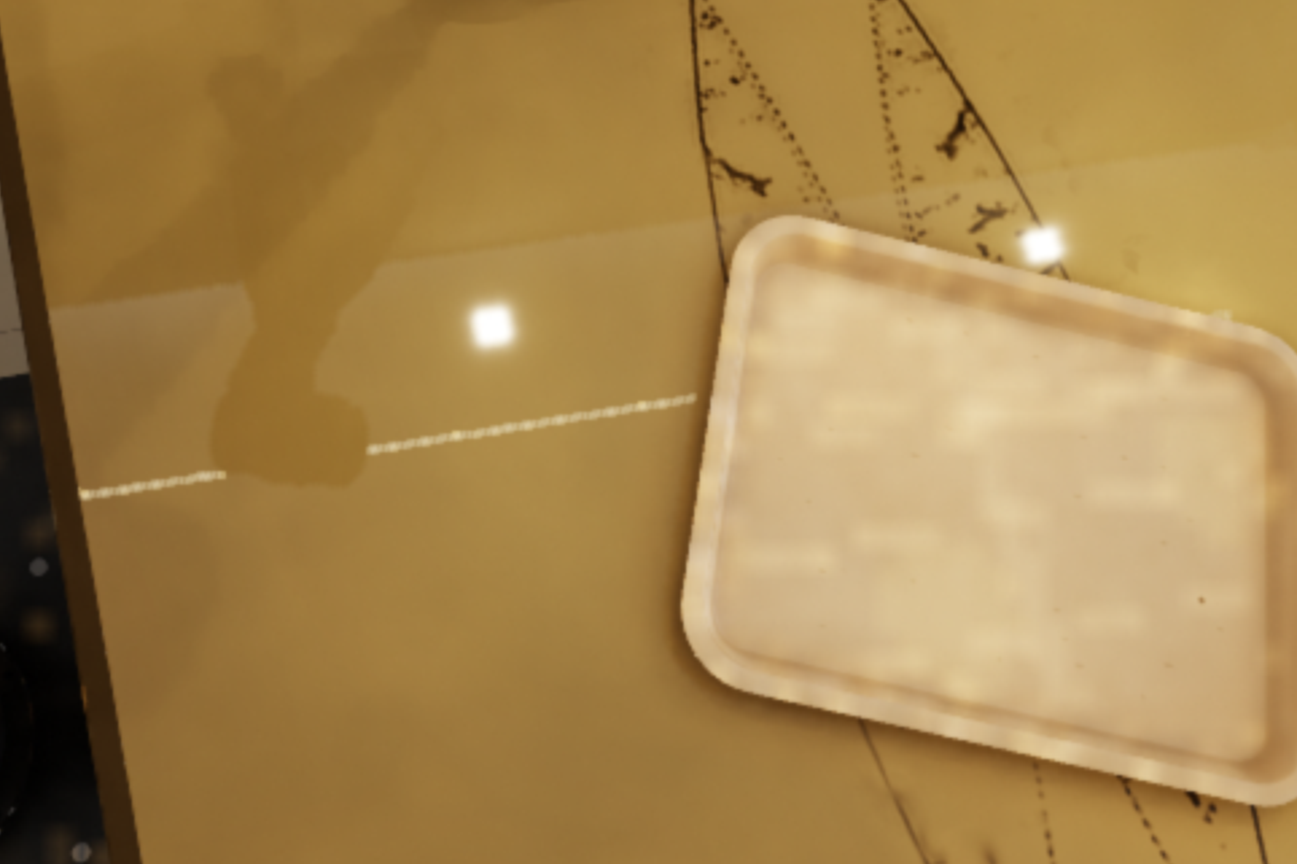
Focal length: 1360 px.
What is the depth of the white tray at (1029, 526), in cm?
67.1
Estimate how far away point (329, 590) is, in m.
0.599
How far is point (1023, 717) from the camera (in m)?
0.618
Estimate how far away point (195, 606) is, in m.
0.589
